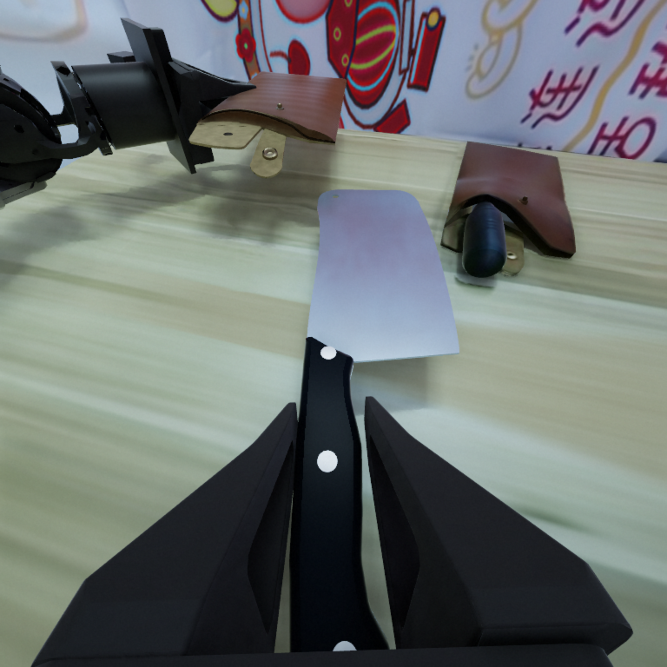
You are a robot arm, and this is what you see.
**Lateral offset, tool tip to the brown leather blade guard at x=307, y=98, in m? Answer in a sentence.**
The lateral offset of the brown leather blade guard at x=307, y=98 from the gripper fingertips is 0.019 m to the left.

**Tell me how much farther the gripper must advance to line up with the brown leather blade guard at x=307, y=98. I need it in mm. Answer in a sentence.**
The approach-axis offset between the TCP and the brown leather blade guard at x=307, y=98 is 266 mm.

